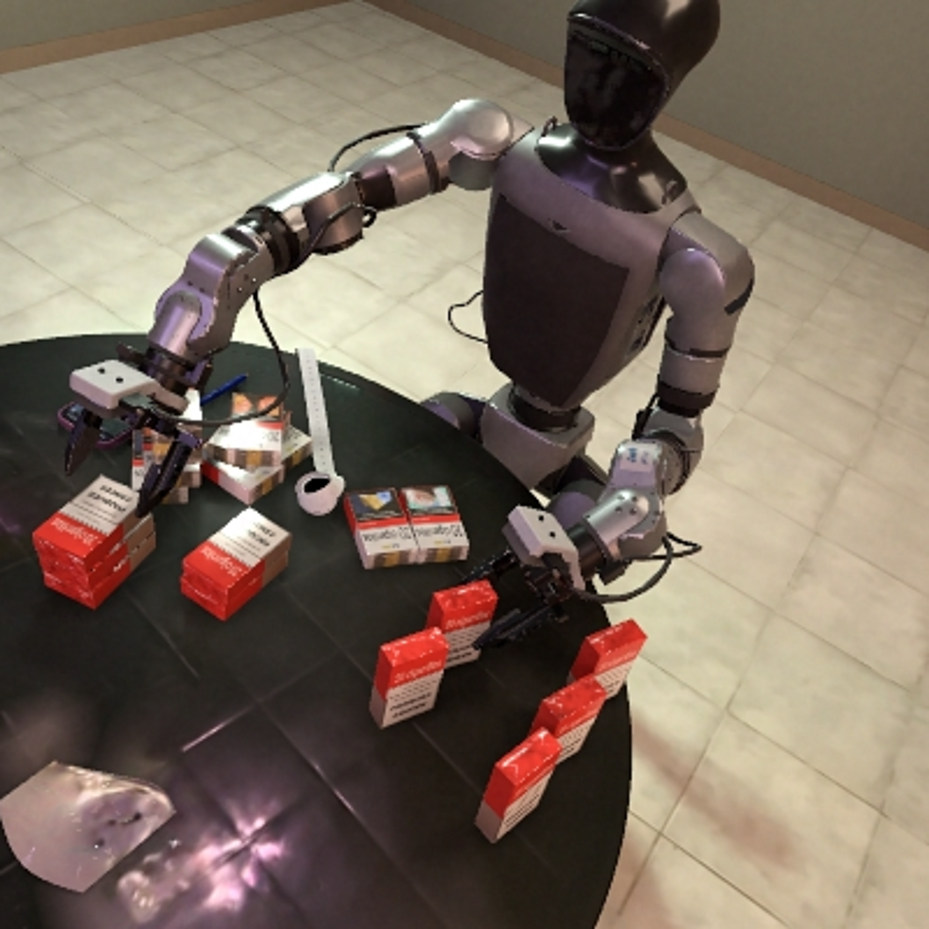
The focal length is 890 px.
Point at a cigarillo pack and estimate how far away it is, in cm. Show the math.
Location: (112, 509)
Endpoints: (53, 558), (129, 487)
Size in the image = √((129 - 53)² + (558 - 487)²) = 104 px
Actual size ≈ 9.4 cm
Depth = focal length × actual size / size in the image = 890 × 9.4 / 104 = 80.4 cm
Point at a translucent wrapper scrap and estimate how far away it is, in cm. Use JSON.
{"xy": [45, 818], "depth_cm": 66.9}
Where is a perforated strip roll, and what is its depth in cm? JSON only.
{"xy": [323, 498], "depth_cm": 93.7}
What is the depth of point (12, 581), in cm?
82.8
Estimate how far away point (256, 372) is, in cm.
112.3
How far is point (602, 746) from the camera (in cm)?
81.2
